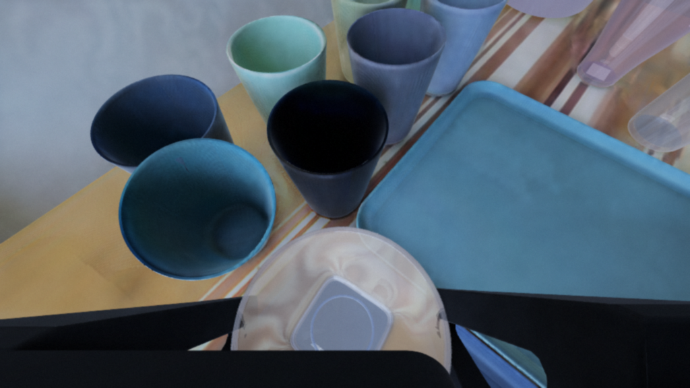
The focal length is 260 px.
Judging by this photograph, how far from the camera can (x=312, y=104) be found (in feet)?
0.659

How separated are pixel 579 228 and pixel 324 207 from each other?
238 mm

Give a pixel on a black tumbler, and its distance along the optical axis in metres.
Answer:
[315,123], 0.217 metres

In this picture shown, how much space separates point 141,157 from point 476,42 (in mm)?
318

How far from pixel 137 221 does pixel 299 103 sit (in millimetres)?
126

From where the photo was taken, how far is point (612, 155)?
0.912ft

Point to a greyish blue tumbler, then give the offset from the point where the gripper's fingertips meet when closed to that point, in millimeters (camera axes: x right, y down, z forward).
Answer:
(390, 70), offset (35, -139, 90)

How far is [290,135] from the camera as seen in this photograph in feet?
0.669

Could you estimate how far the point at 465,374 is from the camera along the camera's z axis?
0.079 metres

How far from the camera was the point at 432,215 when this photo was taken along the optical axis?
0.251 meters

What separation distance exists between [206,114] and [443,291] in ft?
0.727

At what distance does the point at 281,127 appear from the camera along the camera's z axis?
0.621 feet

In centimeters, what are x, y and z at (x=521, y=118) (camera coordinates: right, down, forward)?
(20.5, -8.8, 30.5)

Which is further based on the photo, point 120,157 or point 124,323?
point 120,157

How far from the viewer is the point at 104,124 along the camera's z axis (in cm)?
17.8

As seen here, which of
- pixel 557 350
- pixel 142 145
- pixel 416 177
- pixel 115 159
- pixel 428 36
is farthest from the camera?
pixel 416 177

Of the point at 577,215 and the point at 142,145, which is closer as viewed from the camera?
the point at 142,145

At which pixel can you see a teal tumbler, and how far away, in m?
(162, 203), 0.171 m

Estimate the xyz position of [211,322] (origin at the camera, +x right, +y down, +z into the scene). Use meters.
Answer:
(-0.036, 0.035, 0.071)

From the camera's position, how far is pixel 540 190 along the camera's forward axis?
26.3 cm
